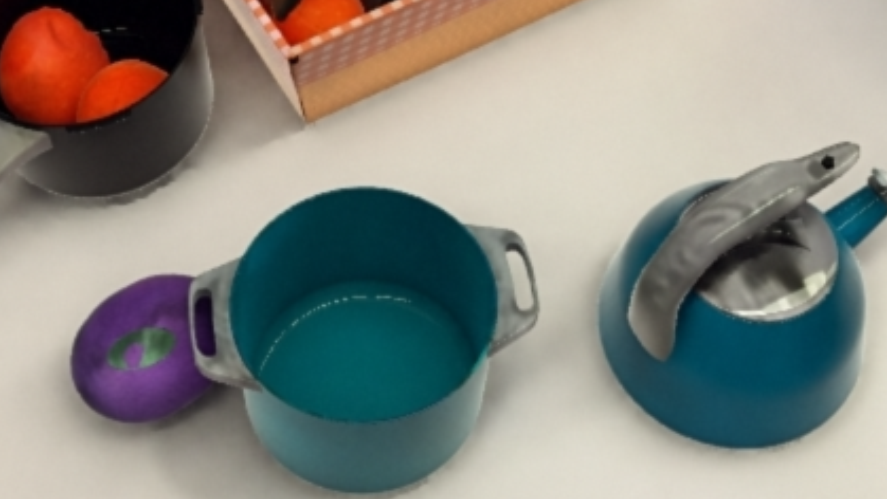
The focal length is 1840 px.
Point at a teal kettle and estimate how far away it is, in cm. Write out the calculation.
Pixel: (665, 373)
Opposite edges: (620, 246), (865, 319)
Span in pixels = √((865 − 620)² + (319 − 246)²) = 256 px
True span ≈ 11.4 cm
Depth = focal length × true span / span in pixels = 1840 × 11.4 / 256 = 81.9 cm
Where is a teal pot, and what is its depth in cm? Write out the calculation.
Pixel: (327, 297)
Opposite edges: (253, 427), (490, 226)
Span in pixels = √((490 − 253)² + (427 − 226)²) = 311 px
True span ≈ 13.2 cm
Depth = focal length × true span / span in pixels = 1840 × 13.2 / 311 = 78.1 cm
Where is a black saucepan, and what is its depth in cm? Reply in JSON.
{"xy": [77, 159], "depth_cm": 84.3}
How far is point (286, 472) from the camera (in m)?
0.808
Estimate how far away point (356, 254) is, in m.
0.846
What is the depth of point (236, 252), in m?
0.877
